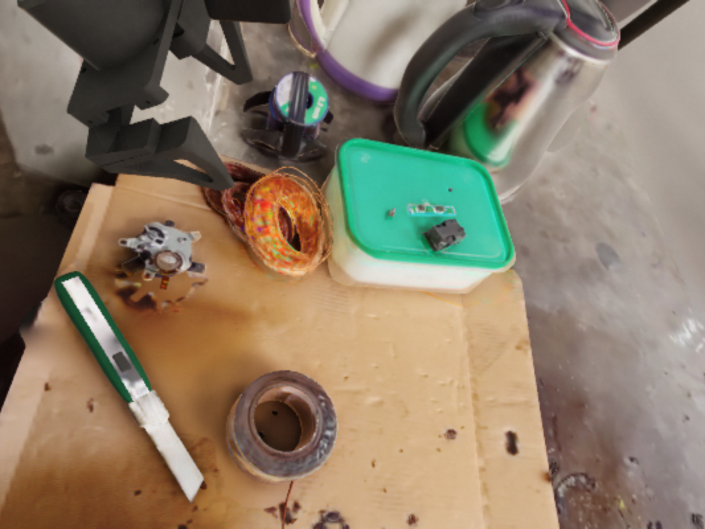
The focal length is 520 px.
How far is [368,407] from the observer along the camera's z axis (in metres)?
0.488

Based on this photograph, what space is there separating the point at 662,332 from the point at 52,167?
2.638 ft

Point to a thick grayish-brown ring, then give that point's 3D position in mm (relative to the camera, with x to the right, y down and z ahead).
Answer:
(311, 394), at (-34, 108, 432)

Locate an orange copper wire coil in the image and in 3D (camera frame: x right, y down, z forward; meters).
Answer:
[266,241], at (-0.080, -0.021, 0.485)

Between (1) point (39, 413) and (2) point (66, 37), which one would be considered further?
(1) point (39, 413)

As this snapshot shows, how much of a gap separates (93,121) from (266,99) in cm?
32.2

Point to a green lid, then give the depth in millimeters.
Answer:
(413,177), 561 millimeters

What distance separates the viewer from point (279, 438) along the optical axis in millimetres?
443

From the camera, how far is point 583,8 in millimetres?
530

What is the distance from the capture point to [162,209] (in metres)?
0.506

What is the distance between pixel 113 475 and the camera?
0.382 meters

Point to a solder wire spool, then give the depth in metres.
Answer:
[285, 135], 0.565 metres

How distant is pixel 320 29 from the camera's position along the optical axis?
658mm

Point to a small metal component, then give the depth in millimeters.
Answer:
(155, 257), 454 millimeters

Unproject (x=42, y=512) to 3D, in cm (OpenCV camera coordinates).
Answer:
(-21.3, 17.0, 35.6)

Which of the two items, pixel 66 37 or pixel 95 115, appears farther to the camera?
pixel 95 115

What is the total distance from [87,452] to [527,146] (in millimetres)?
538

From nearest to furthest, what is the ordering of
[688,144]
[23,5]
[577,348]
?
[23,5] → [577,348] → [688,144]

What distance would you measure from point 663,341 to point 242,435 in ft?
1.924

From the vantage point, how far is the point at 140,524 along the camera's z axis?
374 millimetres

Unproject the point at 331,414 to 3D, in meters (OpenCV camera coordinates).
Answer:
(-0.018, 0.124, 0.431)

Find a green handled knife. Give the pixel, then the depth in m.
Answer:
(139,396), 0.405 m

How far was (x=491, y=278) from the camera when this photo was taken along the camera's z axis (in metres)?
0.621
